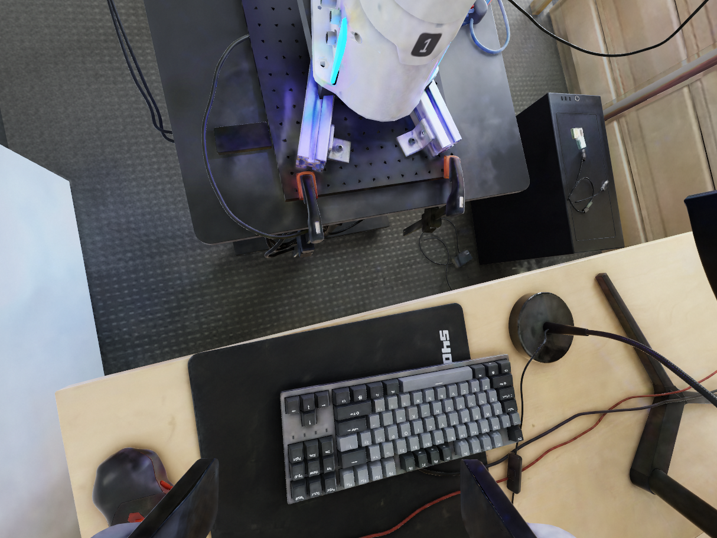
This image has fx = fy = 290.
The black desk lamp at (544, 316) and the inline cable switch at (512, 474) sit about 258 mm from each other.
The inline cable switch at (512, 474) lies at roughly 471 mm from the camera.
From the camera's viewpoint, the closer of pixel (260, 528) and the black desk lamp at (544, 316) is pixel (260, 528).
